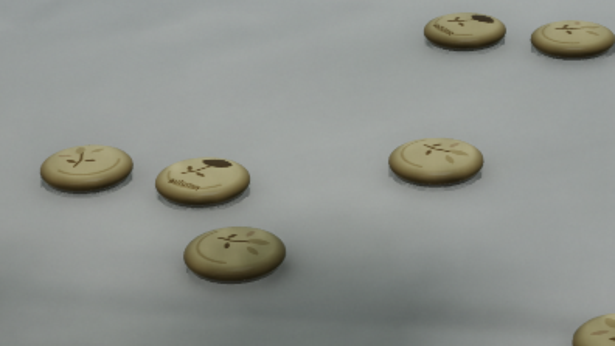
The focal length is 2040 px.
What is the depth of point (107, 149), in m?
0.551
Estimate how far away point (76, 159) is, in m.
0.546
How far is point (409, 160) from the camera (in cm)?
53.4
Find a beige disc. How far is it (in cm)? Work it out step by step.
Position in the image: (59, 174)
Edge pixels: (40, 169), (132, 169)
Size in pixels = 132 − 40 = 92 px
Physical size ≈ 2.5 cm
Depth = focal length × physical size / size in pixels = 2040 × 2.5 / 92 = 55.4 cm
